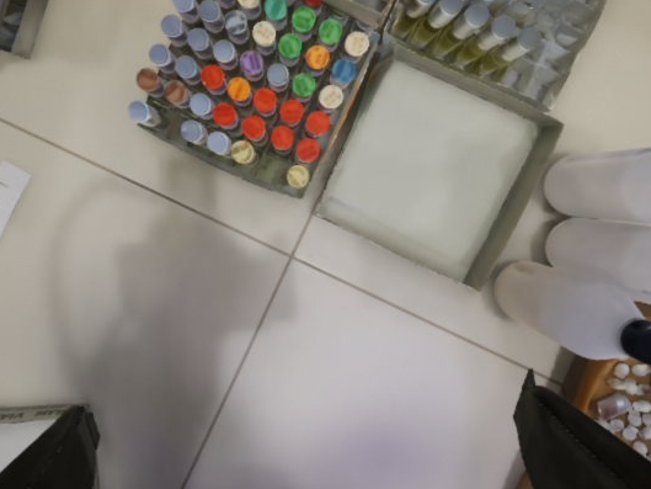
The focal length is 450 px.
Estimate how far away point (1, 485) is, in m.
0.07
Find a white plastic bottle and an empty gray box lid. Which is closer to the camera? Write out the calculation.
White plastic bottle: pixel (595, 329), depth: about 28.0 cm
Empty gray box lid: pixel (443, 186), depth: about 39.1 cm
Depths: 28.0 < 39.1
Closer to the camera: white plastic bottle
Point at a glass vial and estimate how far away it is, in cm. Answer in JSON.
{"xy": [401, 28], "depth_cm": 36.3}
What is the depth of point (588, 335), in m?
0.28
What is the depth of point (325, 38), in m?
0.31
